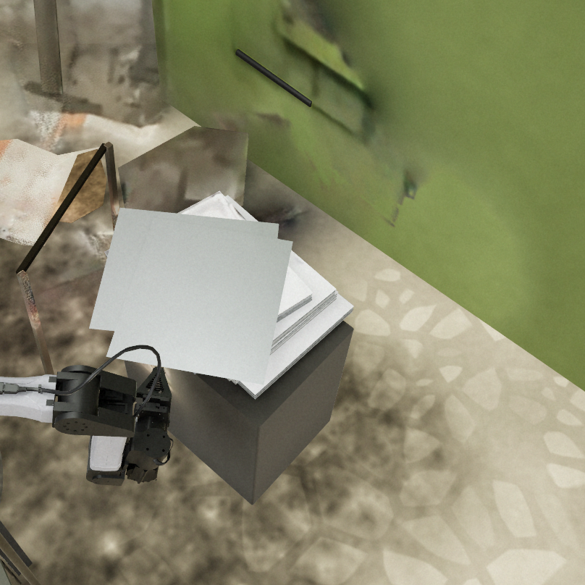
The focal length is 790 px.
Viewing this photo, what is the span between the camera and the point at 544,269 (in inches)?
83.73

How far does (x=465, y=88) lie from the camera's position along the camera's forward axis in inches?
75.27

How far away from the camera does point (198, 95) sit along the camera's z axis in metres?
2.71

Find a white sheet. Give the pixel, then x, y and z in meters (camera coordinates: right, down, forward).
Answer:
(217,203), at (-0.176, -0.209, 1.837)

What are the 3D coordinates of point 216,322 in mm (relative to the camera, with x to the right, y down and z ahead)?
(-161, 63, 1656)

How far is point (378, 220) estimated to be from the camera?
247.9 cm

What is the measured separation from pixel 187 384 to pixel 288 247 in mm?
387

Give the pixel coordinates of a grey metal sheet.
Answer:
(213, 289)

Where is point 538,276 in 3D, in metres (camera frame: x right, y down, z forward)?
(0.675, -0.043, 2.160)

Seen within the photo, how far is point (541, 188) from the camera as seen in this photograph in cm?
195.2

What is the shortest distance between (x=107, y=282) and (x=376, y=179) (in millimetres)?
983

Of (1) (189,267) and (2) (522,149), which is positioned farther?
(2) (522,149)

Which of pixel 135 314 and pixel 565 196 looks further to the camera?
pixel 565 196

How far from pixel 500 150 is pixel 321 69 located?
1.899 ft

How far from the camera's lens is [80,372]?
1233 mm

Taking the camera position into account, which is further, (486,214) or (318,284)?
(486,214)

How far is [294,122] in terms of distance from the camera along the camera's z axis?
8.045 ft

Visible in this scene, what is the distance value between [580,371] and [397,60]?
1044 millimetres

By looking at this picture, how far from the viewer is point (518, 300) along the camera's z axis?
2279 millimetres
